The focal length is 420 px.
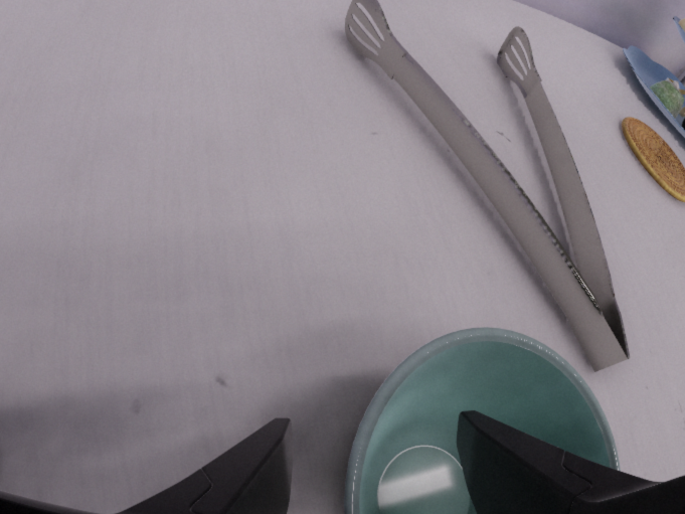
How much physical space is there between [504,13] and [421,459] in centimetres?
48.6

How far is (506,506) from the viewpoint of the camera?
0.225 ft

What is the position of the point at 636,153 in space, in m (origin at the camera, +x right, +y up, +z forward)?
(0.277, 0.106, 0.328)

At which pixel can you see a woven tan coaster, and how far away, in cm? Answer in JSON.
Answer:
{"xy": [649, 142], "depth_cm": 35.1}

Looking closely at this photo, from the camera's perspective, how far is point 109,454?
0.121m

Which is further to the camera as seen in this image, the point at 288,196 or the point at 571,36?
the point at 571,36

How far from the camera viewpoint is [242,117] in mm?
216

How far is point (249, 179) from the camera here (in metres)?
0.195

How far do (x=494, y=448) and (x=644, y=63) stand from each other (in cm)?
72.5

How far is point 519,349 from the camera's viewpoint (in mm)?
115

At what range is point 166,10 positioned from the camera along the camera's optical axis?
26.1 centimetres

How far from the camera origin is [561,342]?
0.194 metres

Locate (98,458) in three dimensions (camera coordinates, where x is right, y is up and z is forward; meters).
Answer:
(-0.086, -0.068, 0.119)

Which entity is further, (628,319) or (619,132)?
(619,132)

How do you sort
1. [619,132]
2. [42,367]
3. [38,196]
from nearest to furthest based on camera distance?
1. [42,367]
2. [38,196]
3. [619,132]

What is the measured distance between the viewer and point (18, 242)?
149 mm

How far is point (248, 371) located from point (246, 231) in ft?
0.203

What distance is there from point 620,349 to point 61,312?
251mm
